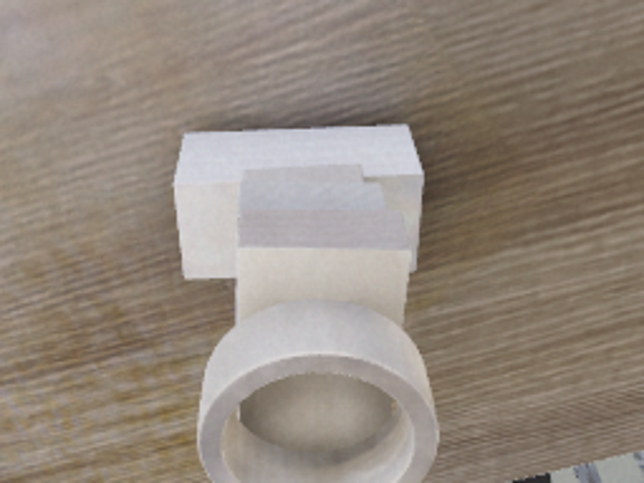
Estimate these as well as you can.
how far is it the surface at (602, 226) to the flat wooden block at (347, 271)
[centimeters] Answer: About 13.5 centimeters apart.
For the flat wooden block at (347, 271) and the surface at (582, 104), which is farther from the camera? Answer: The surface at (582, 104) is further.
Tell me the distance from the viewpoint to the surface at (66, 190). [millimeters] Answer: I'd estimate 230 millimeters.
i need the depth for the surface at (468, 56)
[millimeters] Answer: It's roughly 217 millimeters from the lens.
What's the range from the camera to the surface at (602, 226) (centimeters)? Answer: The surface at (602, 226) sits about 24.8 centimeters away.
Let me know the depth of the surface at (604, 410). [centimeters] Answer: 28.9 centimeters, roughly.
